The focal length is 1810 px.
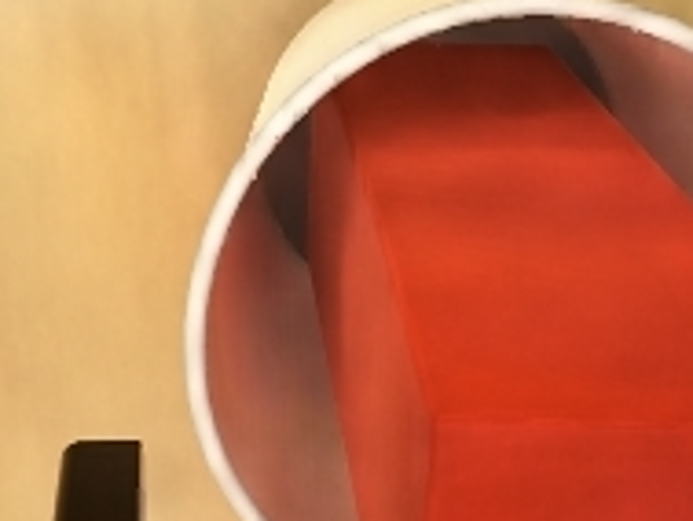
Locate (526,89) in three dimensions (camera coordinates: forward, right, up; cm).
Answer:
(25.5, 2.5, 2.4)

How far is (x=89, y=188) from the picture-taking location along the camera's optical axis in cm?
29.5

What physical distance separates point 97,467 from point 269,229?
140mm

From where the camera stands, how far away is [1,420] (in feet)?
1.006

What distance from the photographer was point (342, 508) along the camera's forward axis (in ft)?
0.774

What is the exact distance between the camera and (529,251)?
0.184 meters

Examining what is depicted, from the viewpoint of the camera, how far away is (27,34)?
286mm

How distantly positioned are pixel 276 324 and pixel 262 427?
3.3cm

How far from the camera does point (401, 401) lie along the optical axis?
0.163 m

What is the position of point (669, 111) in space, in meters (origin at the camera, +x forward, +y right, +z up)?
(0.259, 0.045, 0.021)

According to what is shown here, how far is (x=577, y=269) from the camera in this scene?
0.179 m

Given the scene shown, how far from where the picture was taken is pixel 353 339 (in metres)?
0.214

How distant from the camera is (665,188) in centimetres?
20.9

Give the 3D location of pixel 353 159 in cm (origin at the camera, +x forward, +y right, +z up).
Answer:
(21.9, 0.1, 1.2)
